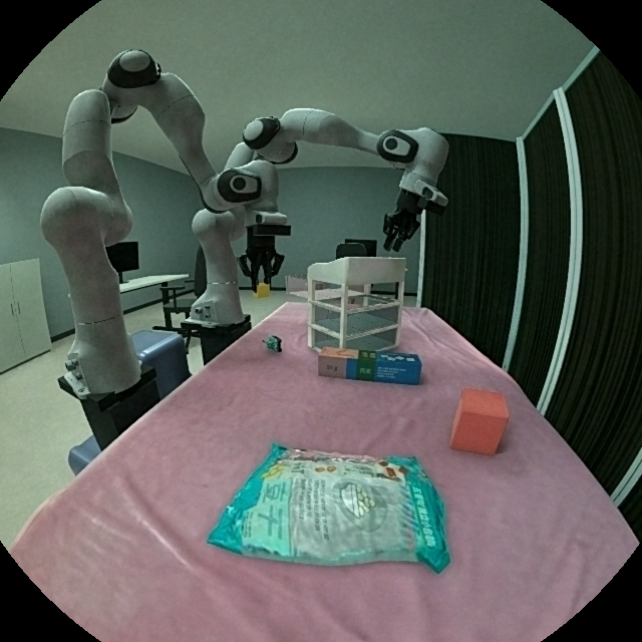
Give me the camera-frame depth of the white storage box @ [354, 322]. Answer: approx. 24.0 inches
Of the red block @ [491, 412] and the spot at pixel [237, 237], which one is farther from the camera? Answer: the spot at pixel [237, 237]
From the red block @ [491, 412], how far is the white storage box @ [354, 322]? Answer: approx. 14.6 inches
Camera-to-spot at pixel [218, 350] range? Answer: approx. 34.3 inches
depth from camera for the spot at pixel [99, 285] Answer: approx. 14.2 inches
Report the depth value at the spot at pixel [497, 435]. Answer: approx. 11.3 inches
